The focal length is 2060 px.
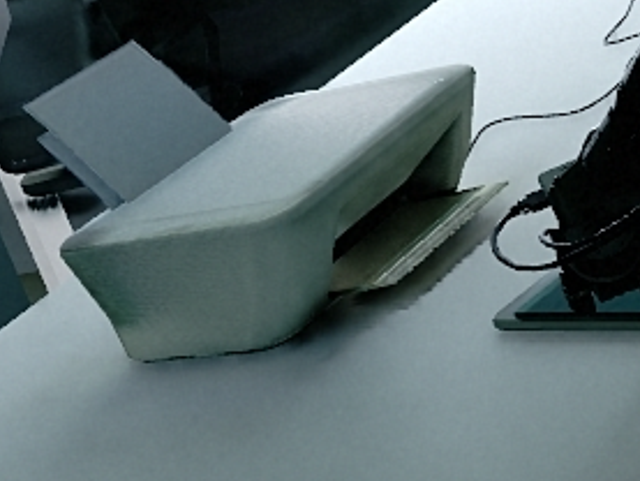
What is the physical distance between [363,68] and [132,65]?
815 mm

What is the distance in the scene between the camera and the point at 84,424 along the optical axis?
216.8 centimetres

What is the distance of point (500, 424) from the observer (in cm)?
178.1

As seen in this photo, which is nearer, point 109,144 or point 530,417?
point 530,417

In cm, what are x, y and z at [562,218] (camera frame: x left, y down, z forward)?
(-18.6, -1.7, 158.1)

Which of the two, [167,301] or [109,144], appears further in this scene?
[109,144]

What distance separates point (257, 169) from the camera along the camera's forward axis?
2253 mm

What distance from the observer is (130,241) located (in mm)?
2184

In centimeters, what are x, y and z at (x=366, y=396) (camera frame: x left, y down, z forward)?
(-4.3, 14.6, 195.2)

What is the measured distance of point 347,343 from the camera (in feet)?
6.90

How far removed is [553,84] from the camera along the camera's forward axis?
2.73m

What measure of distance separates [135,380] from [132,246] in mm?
156

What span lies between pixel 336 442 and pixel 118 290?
1.450 feet

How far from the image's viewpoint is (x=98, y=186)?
7.658 ft

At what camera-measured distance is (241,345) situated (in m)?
2.17

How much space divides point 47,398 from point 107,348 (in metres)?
0.12

